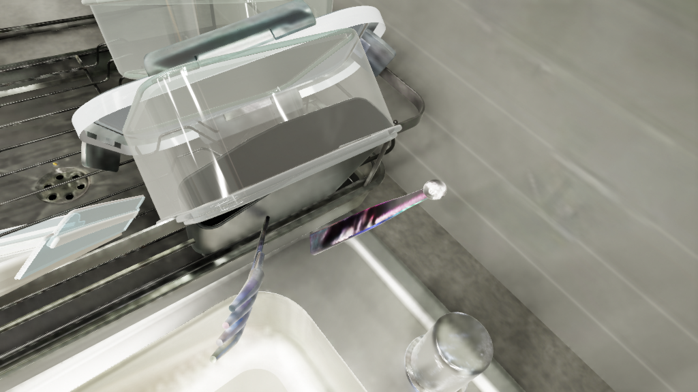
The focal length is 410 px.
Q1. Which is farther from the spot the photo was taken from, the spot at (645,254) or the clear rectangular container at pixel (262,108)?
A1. spot at (645,254)

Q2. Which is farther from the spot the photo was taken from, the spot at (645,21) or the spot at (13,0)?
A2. spot at (13,0)

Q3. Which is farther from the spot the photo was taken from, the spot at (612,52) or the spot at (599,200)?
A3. spot at (599,200)

